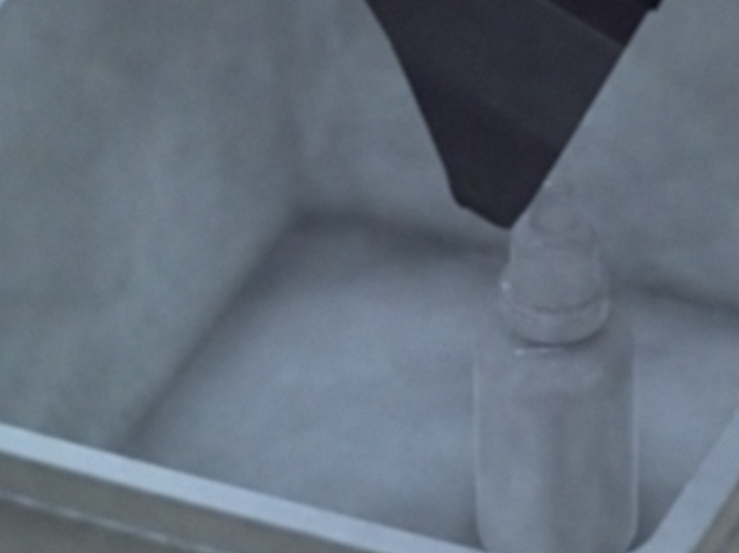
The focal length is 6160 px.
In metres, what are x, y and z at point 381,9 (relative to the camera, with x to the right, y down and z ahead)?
(0.002, -0.047, 1.076)

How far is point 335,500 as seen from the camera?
1.19m

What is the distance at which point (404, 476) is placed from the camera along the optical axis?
1200mm

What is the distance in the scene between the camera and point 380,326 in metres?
1.24

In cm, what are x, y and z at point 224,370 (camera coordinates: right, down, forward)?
(-2.9, 1.9, 122.7)

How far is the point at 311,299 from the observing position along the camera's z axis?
124.4cm

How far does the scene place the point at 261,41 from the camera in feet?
4.02

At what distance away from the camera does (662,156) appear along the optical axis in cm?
122.2

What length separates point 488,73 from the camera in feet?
3.53

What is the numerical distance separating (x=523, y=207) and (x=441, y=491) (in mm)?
110

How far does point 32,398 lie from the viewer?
3.813ft

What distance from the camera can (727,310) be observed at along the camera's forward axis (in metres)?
1.24

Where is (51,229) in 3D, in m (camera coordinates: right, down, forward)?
(-0.060, -0.009, 1.155)

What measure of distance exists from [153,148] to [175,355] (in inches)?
2.00
